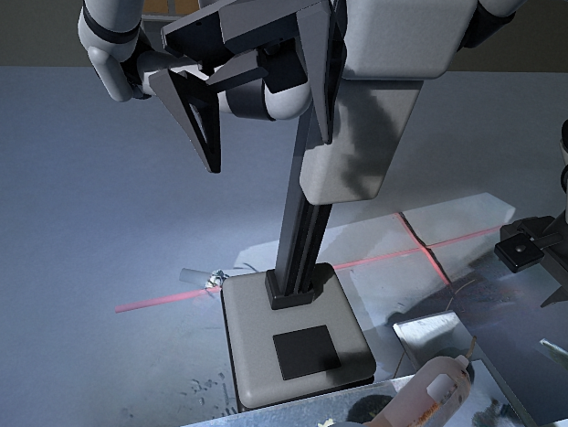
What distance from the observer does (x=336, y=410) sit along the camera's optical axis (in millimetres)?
470

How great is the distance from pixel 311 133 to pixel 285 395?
2.685ft

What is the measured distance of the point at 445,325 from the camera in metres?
0.610

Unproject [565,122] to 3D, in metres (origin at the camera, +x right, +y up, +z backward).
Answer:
(0.373, 0.120, -0.436)

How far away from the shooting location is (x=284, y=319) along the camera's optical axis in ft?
3.868

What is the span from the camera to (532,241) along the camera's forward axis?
450 millimetres

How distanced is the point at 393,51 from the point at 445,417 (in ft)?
1.626

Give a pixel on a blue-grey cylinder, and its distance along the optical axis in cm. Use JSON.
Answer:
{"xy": [204, 279], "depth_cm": 141.8}

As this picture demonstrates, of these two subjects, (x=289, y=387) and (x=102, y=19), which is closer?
(x=102, y=19)

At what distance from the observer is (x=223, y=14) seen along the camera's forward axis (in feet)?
0.687

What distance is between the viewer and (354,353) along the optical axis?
1120mm

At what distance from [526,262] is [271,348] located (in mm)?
847

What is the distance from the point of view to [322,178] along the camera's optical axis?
644 millimetres

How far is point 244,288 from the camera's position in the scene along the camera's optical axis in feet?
4.108

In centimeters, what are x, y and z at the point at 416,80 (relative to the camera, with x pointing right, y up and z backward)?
(22.1, 22.1, -54.6)

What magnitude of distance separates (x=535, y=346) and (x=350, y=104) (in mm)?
559

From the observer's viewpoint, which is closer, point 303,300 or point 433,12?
point 433,12

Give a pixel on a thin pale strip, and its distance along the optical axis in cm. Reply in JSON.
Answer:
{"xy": [553, 349], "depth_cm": 59.5}

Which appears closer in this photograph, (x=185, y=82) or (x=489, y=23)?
(x=185, y=82)
